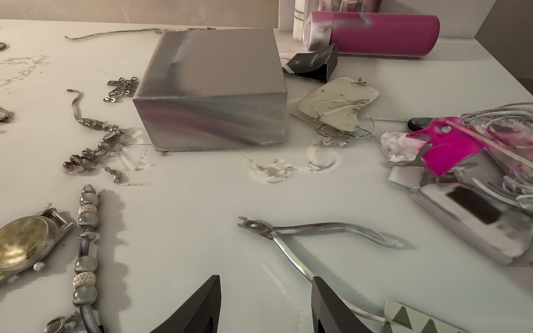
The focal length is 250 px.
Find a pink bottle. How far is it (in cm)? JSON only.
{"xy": [394, 28], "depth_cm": 31.1}
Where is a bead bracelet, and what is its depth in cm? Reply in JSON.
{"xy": [74, 160], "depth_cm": 21.3}
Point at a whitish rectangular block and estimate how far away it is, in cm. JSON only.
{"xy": [493, 229], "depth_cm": 17.2}
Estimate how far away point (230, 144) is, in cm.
23.2
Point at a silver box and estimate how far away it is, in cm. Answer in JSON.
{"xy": [195, 89], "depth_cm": 19.7}
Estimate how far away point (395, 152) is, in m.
0.217
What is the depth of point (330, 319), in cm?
7.3
